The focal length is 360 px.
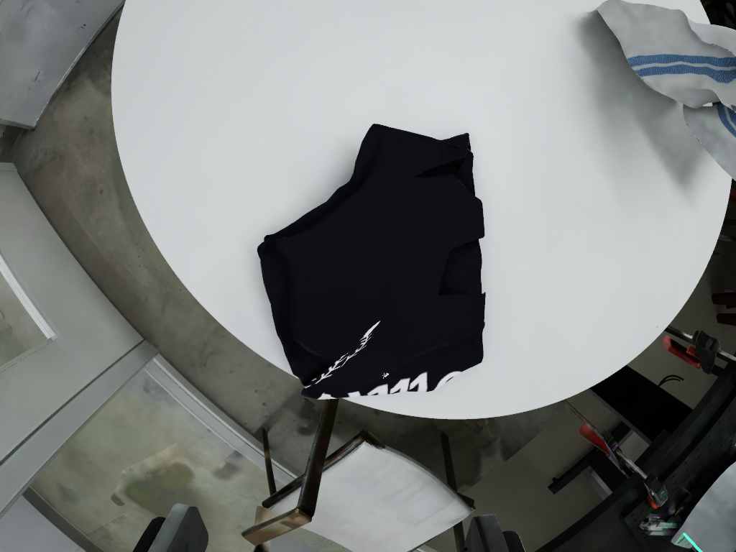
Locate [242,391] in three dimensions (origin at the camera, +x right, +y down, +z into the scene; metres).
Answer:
(-0.427, 0.392, 1.129)

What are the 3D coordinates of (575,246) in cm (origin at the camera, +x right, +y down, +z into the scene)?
(23.4, -3.4, 35.8)

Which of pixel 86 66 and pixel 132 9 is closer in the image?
pixel 132 9

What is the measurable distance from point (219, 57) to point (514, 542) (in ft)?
1.349

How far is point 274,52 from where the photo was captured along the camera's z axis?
0.970 feet

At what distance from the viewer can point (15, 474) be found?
386 mm

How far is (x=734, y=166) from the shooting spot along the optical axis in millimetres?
263

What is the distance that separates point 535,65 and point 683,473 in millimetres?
564

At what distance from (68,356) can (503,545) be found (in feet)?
3.590

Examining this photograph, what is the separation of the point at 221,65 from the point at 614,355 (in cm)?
57.9

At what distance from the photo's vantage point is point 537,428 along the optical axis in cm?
124.5

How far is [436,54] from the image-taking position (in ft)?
1.004

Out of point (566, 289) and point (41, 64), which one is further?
point (41, 64)

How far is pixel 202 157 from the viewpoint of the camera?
31.4cm

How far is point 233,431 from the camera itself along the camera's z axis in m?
1.134

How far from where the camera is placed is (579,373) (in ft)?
1.299

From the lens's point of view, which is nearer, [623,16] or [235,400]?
[623,16]
